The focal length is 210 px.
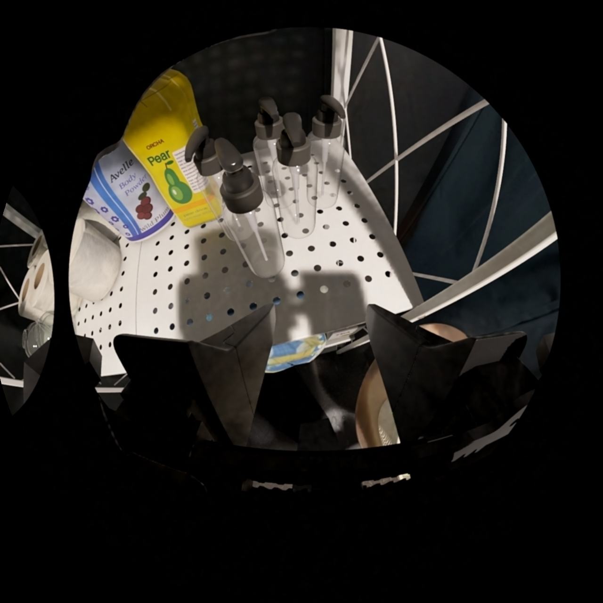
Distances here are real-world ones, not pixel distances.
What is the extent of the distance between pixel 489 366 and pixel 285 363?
0.44 m

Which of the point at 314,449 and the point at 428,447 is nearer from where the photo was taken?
the point at 428,447

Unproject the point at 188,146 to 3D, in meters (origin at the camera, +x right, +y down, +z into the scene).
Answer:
(-0.077, -0.106, 0.105)

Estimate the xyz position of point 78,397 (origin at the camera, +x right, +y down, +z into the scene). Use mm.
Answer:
(-16, 7, 8)

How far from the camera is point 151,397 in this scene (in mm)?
41

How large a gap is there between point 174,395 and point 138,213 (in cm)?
27.5

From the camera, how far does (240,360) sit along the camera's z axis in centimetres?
6.7

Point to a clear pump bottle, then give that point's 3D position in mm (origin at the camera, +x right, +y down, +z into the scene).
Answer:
[288,165], at (-10, -106, 144)

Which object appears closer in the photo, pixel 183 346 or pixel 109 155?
pixel 183 346

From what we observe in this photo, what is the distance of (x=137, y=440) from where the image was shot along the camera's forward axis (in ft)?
0.12

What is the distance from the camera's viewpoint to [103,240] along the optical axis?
0.21 m

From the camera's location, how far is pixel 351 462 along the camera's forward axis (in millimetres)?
29

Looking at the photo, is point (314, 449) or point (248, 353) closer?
point (248, 353)

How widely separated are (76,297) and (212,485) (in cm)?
41.6

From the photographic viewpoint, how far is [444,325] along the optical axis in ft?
1.78

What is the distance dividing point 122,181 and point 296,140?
0.674ft

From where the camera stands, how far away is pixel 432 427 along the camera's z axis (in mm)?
54

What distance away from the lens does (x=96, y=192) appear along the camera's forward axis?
0.458 feet
